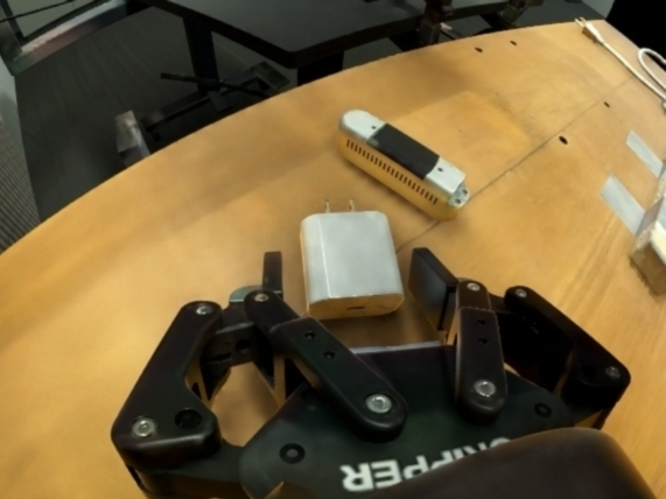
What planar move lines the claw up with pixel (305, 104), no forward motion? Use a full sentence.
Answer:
You point straight at pixel (305, 104) after moving 0.9 cm to the left and 7.1 cm up.
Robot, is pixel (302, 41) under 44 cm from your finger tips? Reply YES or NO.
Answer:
YES.
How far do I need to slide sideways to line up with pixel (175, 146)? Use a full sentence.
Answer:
Laterally, pixel (175, 146) lies away from the gripper tips by 9.5 cm to the left.
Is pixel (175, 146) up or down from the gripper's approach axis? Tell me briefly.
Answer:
It's up.
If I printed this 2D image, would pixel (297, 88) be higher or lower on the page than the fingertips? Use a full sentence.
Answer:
Pixel (297, 88) is higher in the 2D image.
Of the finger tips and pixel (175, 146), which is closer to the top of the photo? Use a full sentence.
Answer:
Pixel (175, 146) is closer to the top edge than the finger tips.
